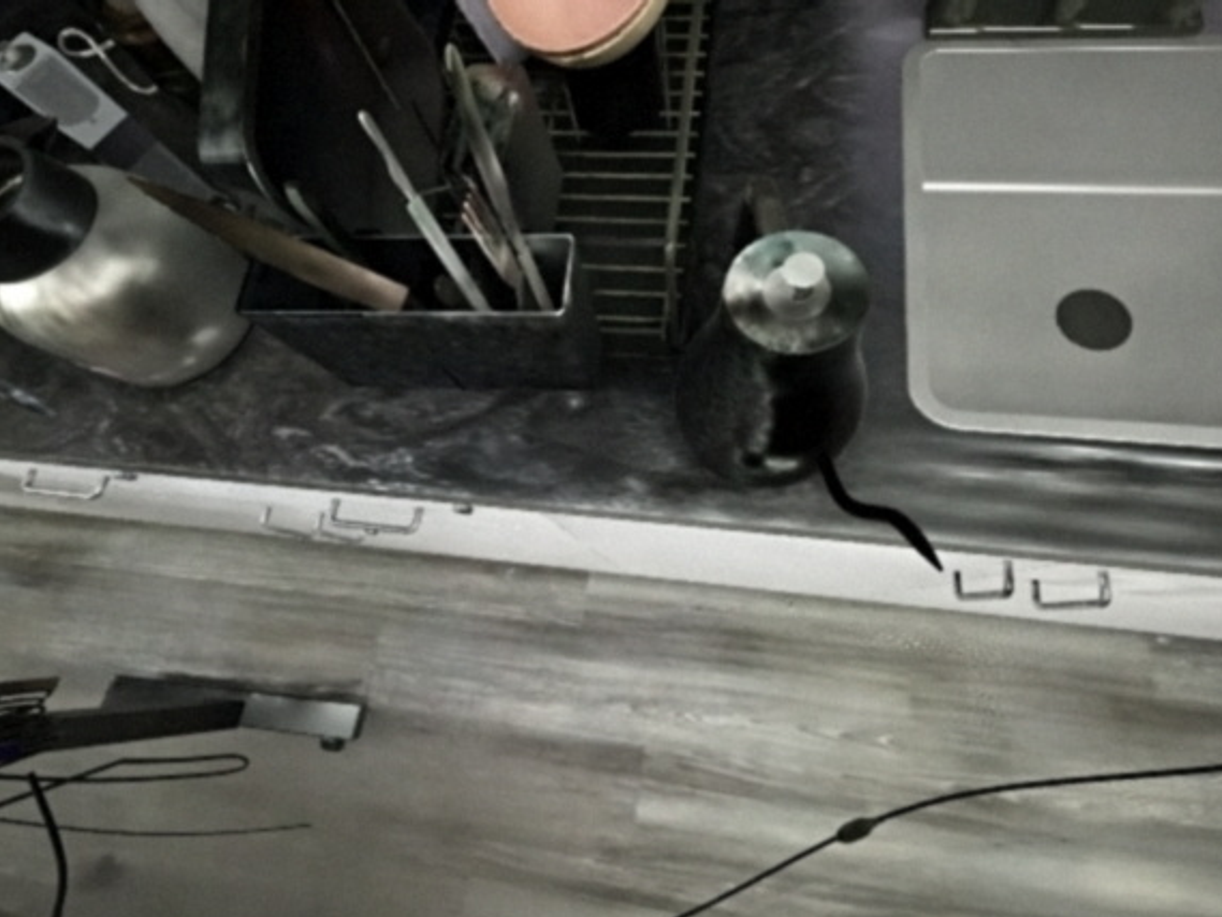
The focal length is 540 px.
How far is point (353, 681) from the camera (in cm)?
126.0
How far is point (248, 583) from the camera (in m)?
1.354
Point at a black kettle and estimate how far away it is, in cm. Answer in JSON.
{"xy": [744, 419], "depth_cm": 35.1}
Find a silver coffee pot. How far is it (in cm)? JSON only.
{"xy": [91, 306], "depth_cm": 40.9}
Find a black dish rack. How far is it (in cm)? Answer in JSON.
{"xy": [681, 147], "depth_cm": 33.8}
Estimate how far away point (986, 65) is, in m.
0.546
